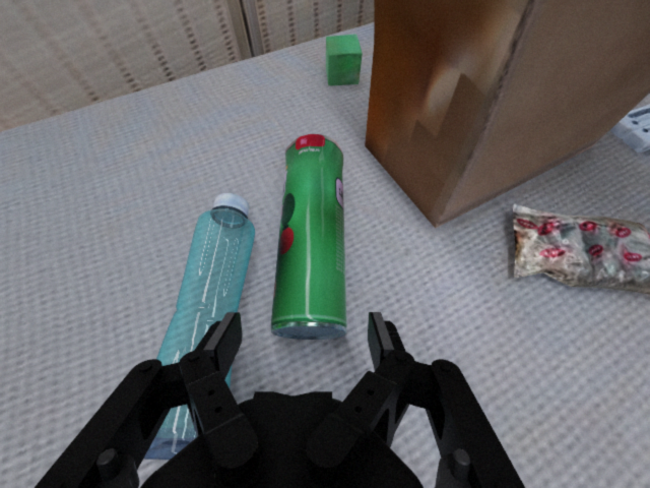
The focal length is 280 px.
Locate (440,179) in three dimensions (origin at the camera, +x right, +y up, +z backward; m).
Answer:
(0.118, 0.066, -0.287)

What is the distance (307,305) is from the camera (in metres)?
0.224

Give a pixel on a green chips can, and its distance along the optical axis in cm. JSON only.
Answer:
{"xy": [316, 162], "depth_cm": 29.4}

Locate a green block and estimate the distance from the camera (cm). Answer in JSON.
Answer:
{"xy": [345, 52], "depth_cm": 42.3}

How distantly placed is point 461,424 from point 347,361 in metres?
0.179

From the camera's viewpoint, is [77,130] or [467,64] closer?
[467,64]

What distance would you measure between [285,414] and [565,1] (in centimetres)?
25.3

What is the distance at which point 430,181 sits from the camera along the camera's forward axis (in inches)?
12.00

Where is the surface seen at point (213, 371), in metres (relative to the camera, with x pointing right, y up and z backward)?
(-0.048, -0.055, -0.120)

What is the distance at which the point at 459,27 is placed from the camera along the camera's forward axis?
0.652 ft

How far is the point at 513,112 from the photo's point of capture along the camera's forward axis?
0.699ft

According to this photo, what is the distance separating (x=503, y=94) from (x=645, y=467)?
12.56 inches

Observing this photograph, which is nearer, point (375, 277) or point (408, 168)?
point (375, 277)

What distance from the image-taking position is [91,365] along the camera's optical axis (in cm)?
26.6

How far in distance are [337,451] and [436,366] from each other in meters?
0.063

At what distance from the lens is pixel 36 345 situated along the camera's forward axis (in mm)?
275

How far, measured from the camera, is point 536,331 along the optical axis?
0.915ft

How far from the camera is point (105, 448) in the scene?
0.089 metres

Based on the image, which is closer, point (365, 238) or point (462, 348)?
point (462, 348)
